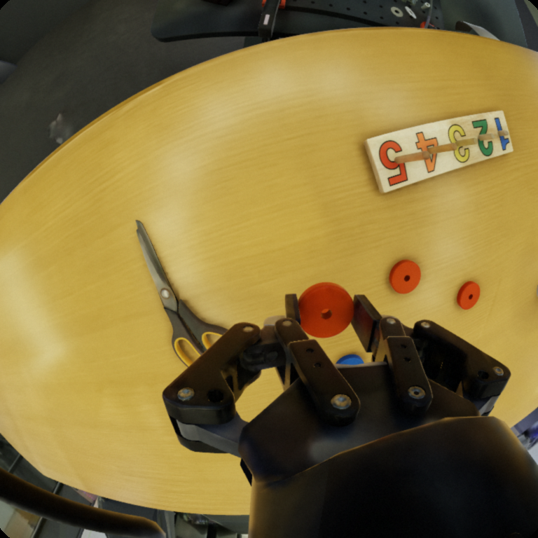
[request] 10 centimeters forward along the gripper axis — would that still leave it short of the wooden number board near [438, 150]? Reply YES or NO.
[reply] NO
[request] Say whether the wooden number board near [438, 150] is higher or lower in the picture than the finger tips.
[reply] The wooden number board near [438, 150] is higher in the picture.
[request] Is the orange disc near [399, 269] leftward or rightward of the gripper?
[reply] Right, I think.
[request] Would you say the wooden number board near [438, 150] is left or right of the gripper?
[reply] For the wooden number board near [438, 150], it's right.
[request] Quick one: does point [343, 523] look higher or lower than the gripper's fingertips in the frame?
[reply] Point [343, 523] is lower in the frame.
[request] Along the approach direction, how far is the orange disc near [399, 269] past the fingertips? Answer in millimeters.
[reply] The orange disc near [399, 269] is 85 millimeters ahead.
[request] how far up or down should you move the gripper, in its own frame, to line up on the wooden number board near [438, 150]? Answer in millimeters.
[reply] The TCP, moving up or down in the gripper's frame to center on the wooden number board near [438, 150], needs to go 124 millimeters up.
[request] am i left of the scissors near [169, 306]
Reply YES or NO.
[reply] NO
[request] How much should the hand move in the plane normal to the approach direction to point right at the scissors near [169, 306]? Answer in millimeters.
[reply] The gripper should go 147 millimeters left and 42 millimeters down.
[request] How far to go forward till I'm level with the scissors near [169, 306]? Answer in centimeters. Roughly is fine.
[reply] 8 centimeters from the fingertips.
